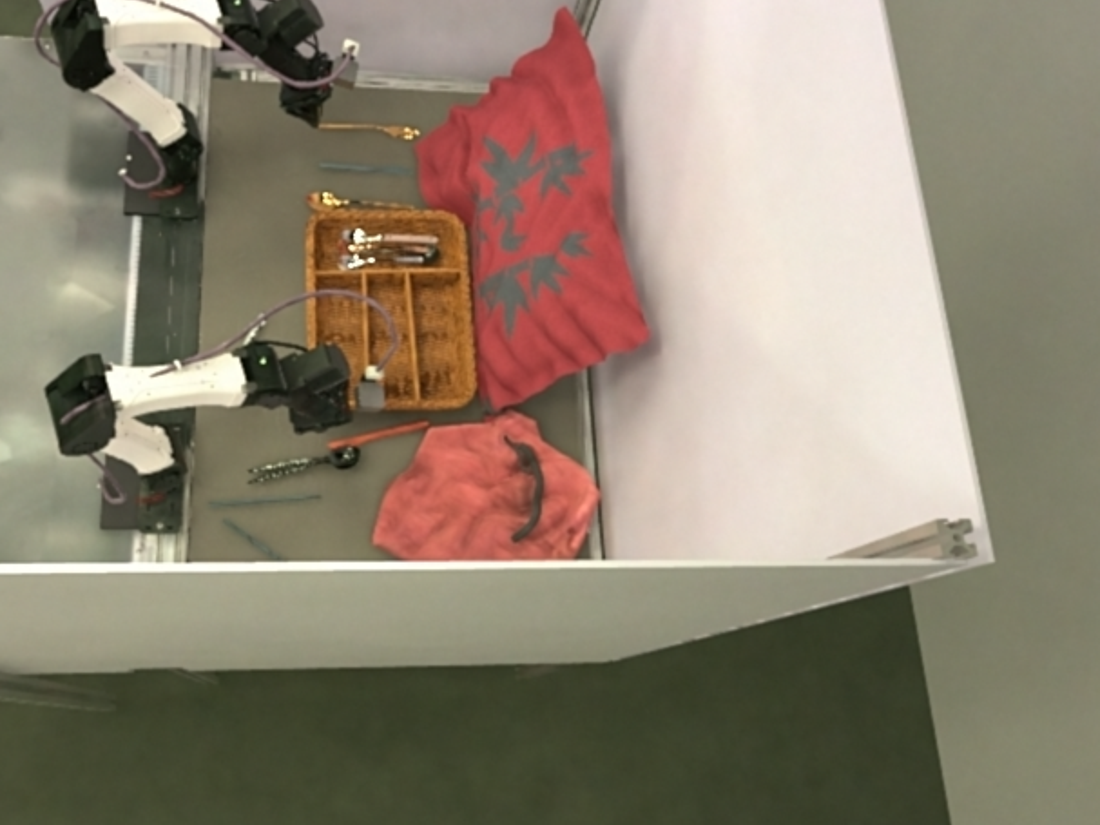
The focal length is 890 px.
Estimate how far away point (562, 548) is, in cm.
158.8
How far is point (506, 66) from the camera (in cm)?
190.6
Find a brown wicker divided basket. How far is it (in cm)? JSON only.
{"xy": [453, 280], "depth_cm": 172.9}
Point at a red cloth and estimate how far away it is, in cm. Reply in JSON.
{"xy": [504, 193], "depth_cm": 160.0}
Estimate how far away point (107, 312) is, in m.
1.64
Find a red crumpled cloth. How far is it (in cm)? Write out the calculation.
Pixel: (472, 488)
Edges: (413, 460), (581, 544)
Apparent size = sqrt((581 - 413)**2 + (544 - 460)**2) = 188 px
Physical size ~ 33.6 cm
Distance from the camera = focal length * physical size / apparent size = 890 * 33.6 / 188 = 159.1 cm
